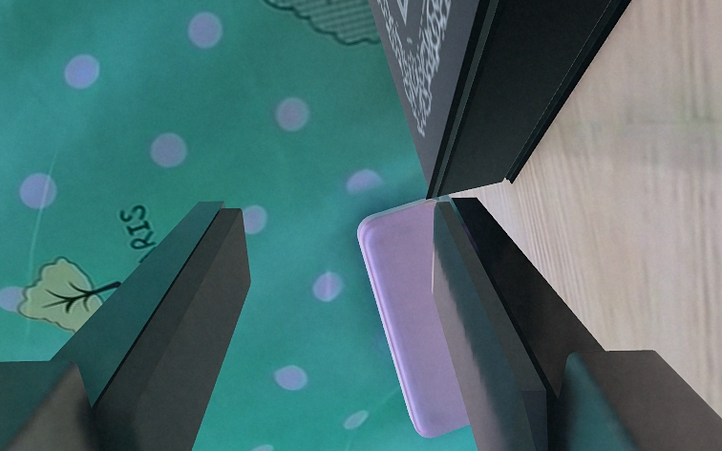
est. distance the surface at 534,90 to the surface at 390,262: 229 mm.
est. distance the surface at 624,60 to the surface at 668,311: 92 mm.
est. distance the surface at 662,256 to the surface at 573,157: 56 mm.
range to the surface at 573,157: 205 mm.
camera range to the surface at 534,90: 187 mm.
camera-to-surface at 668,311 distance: 177 mm.
